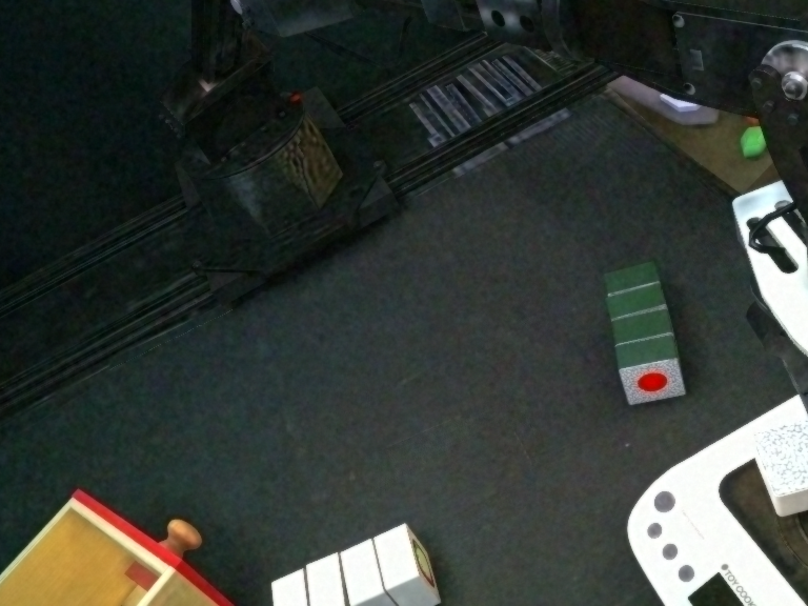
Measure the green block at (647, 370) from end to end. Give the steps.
Physical size: about 3.7 cm
Edge pixels: (619, 376), (679, 364)
Size in pixels = sqrt((679 - 619)^2 + (376 - 364)^2) = 61 px
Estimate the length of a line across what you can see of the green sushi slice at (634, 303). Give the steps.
Physical size: about 3.7 cm
Edge pixels: (608, 311), (663, 296)
Size in pixels = sqrt((663 - 608)^2 + (311 - 296)^2) = 57 px
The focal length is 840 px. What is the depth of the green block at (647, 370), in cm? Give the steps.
Distance from the camera = focal length * physical size / size in pixels = 840 * 3.7 / 61 = 51.0 cm
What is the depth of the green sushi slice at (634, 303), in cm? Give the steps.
Distance from the camera = focal length * physical size / size in pixels = 840 * 3.7 / 57 = 54.5 cm
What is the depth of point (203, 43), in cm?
60.9
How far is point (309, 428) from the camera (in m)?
0.632
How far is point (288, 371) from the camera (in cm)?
68.5
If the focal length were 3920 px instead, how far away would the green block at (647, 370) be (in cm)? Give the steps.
Distance from the camera = focal length * physical size / size in pixels = 3920 * 3.7 / 61 = 237.8 cm
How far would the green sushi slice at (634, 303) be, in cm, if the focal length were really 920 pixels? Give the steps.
Distance from the camera = focal length * physical size / size in pixels = 920 * 3.7 / 57 = 59.7 cm
